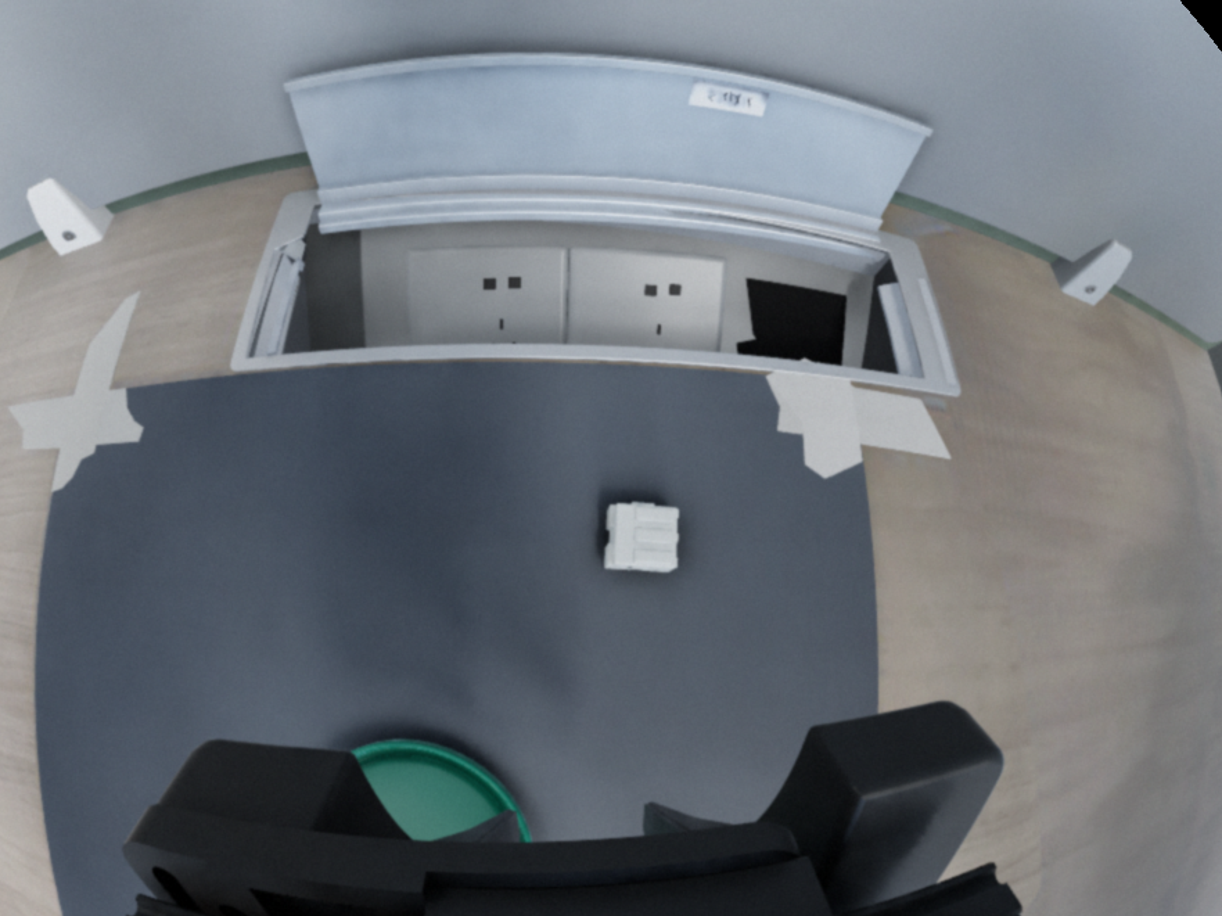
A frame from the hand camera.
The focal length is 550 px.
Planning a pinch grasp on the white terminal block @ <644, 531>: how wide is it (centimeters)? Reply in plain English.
The white terminal block @ <644, 531> is approximately 2.5 centimeters in width.
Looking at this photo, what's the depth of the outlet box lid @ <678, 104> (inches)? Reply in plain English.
In this image, the depth of the outlet box lid @ <678, 104> is roughly 7.7 inches.
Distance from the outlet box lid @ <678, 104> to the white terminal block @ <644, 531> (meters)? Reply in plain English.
The real-world distance between the white terminal block @ <644, 531> and the outlet box lid @ <678, 104> is approximately 0.194 meters.
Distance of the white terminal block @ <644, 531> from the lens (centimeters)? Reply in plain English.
The estimated depth of the white terminal block @ <644, 531> from the camera is 19.7 centimeters.
